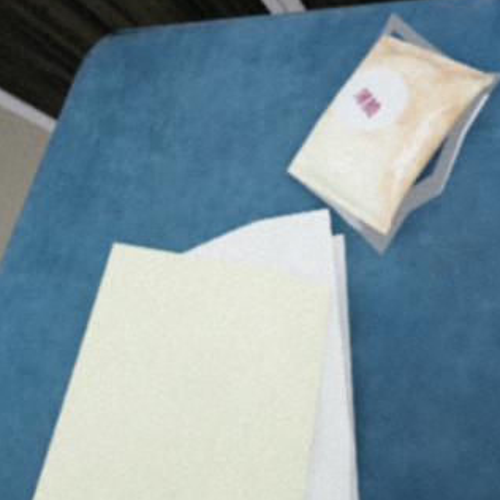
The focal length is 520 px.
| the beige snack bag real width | 9.6 cm |
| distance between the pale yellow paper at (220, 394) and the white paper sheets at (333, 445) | 8.7 cm |
